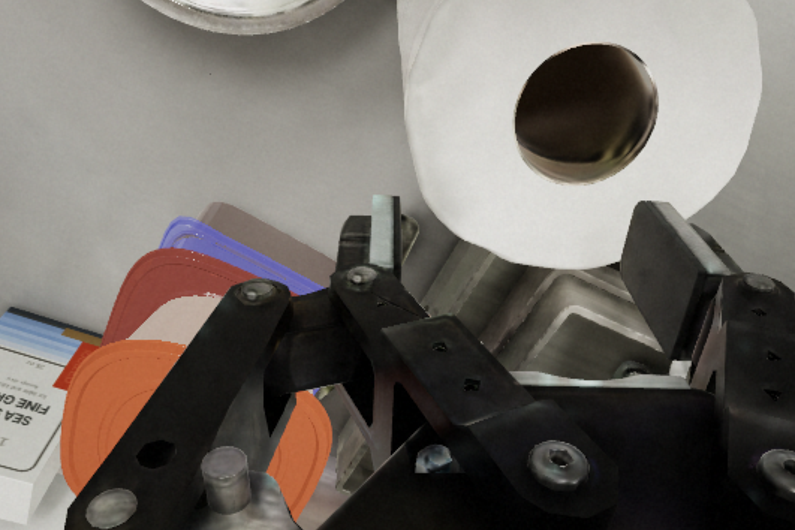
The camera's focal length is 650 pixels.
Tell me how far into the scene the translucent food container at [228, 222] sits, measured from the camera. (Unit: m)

Close to 0.479 metres.

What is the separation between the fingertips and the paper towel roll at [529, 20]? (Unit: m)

Around 0.061 metres, I'd say.

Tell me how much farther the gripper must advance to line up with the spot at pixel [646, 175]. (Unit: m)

Approx. 0.043 metres.

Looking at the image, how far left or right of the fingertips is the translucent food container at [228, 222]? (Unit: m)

0.148 metres to the left, approximately.

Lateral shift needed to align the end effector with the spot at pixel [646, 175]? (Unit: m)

Best guess: 0.050 metres to the right.

